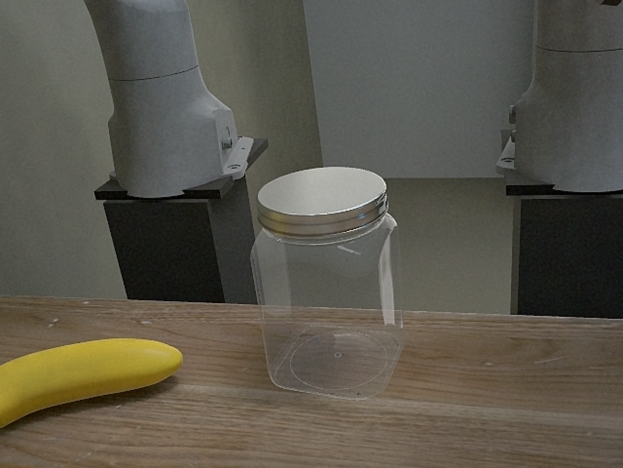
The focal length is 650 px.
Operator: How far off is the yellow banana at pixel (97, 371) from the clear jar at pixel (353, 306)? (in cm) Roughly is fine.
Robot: Close to 18 cm.
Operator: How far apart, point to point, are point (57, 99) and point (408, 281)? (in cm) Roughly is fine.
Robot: About 135 cm apart.
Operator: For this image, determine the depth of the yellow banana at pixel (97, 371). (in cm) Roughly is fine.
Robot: Close to 43 cm.
